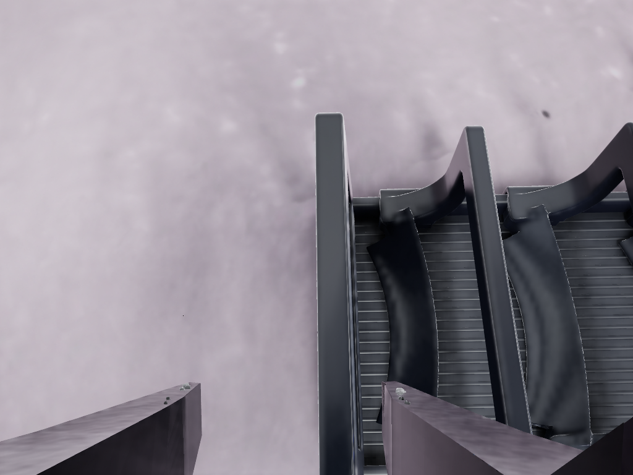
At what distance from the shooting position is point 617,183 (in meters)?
0.205

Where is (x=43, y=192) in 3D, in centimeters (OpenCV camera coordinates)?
(-12.8, -2.1, 26.9)

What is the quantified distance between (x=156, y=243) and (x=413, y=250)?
11.4 cm

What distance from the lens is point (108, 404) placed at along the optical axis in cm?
23.0

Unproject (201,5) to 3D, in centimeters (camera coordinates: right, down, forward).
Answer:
(-6.3, -12.7, 31.2)

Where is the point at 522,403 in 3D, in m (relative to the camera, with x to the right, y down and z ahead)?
(0.055, 0.044, 0.152)

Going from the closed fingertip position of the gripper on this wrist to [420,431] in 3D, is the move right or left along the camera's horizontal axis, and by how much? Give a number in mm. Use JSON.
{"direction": "right", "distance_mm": 18}

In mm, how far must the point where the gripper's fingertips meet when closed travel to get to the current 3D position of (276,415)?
127

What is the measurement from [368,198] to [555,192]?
0.074 metres

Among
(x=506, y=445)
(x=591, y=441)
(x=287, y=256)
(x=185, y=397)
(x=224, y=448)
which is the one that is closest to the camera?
(x=506, y=445)

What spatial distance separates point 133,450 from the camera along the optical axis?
0.073m

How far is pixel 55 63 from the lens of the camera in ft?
0.981

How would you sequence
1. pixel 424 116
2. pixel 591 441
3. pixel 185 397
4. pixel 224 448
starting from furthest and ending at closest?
1. pixel 424 116
2. pixel 224 448
3. pixel 591 441
4. pixel 185 397

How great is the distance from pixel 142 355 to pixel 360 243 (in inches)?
4.03

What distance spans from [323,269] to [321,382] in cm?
3.3

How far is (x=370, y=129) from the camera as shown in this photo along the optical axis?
278mm

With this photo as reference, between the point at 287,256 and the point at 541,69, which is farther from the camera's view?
the point at 541,69

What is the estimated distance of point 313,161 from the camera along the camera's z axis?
27.2 cm

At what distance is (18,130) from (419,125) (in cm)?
19.8

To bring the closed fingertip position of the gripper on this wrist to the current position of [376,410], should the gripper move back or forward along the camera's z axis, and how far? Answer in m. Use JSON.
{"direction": "forward", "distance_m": 0.112}

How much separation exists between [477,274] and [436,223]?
72 millimetres

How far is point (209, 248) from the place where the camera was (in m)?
0.255

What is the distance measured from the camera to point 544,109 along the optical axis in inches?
11.03

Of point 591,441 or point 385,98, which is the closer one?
point 591,441

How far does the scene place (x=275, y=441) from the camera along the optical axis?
22.3 cm

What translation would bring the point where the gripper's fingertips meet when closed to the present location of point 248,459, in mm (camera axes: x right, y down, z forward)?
(-22, 52, 115)
